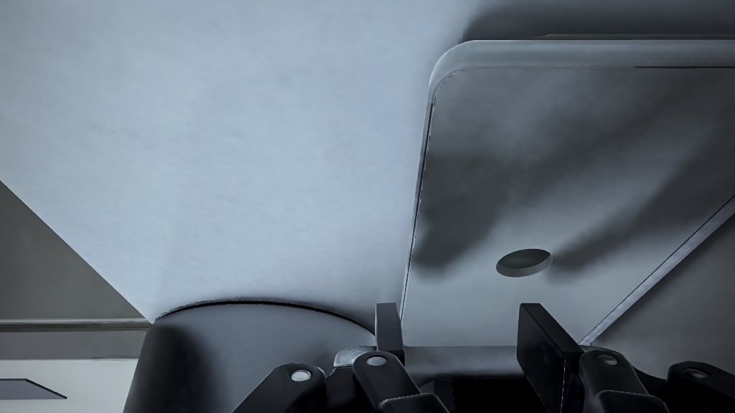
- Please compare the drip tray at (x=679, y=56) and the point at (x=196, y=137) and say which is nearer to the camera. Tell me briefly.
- I'd say the drip tray at (x=679, y=56).
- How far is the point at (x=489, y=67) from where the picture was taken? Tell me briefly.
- It's 9.9 centimeters away.
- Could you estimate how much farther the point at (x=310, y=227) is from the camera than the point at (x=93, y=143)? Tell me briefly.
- It's 4.2 centimeters deeper.
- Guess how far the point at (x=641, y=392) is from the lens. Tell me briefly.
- The point at (x=641, y=392) sits about 10.1 centimeters away.
